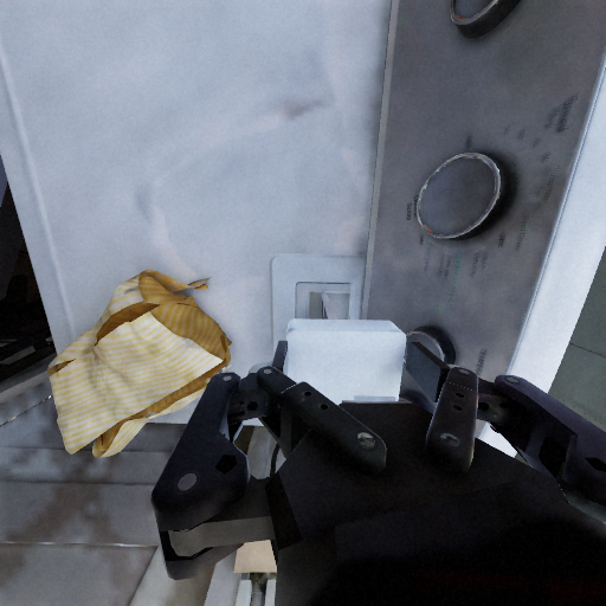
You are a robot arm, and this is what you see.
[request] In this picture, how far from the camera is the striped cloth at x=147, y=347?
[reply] Its depth is about 11 inches.
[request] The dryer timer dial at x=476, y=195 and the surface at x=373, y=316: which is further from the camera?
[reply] The surface at x=373, y=316 sits farther back.
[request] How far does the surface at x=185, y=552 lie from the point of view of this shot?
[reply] Looks like 2 inches.
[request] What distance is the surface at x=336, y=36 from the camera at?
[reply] That's 10 inches.
